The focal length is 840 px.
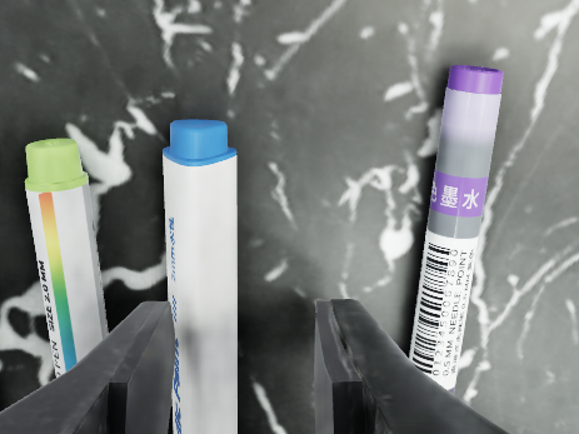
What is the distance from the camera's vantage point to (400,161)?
0.157 m

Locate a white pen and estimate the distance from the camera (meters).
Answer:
[209,259], 0.149 meters

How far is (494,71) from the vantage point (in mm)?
143

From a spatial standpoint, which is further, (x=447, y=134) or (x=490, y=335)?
(x=490, y=335)

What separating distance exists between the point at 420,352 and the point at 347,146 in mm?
41

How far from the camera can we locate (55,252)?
14.9 cm

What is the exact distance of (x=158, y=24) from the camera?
0.487 ft

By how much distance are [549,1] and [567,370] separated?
7.4 centimetres

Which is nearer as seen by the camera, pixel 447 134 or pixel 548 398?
pixel 447 134

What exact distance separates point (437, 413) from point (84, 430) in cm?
4.0

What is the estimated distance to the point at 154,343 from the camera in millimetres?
126

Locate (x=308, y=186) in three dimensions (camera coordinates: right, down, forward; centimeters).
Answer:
(0.4, -0.6, 15.8)

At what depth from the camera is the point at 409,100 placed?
15.4 cm

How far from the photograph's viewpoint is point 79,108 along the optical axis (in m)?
0.152

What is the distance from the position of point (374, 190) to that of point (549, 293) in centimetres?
4.1

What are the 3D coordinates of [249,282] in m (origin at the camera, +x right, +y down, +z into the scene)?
(-0.008, 0.013, 0.163)

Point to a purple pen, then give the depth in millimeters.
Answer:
(444,225), 151 millimeters

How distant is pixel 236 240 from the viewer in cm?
15.7

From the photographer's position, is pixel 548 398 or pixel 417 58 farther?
pixel 548 398
